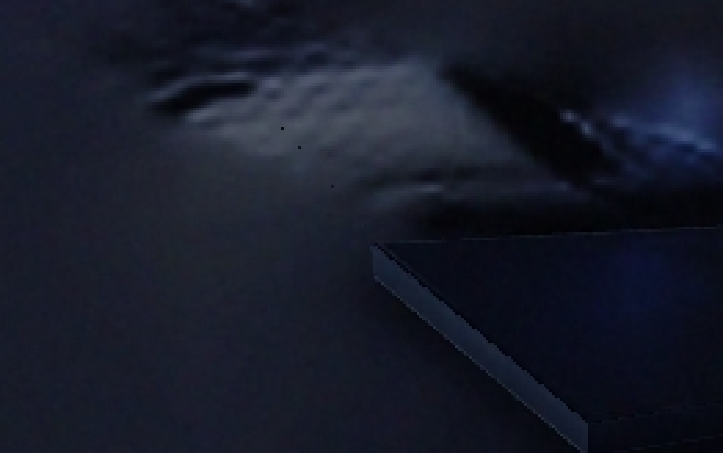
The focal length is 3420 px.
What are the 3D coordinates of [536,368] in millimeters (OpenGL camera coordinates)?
(24, -19, -463)

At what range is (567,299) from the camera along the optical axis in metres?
0.47

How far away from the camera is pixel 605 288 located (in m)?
0.47

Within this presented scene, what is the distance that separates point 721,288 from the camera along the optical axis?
472 mm

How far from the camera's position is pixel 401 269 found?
47.9 cm

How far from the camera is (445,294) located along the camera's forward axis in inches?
18.67

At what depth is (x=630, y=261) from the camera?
1.565ft

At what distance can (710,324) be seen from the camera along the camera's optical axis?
467 millimetres

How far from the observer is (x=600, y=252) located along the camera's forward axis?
478mm

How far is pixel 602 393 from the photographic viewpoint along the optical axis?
1.507ft

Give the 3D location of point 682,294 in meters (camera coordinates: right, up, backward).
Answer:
(0.044, -0.009, -0.472)

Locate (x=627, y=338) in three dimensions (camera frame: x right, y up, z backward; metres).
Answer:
(0.036, -0.015, -0.466)
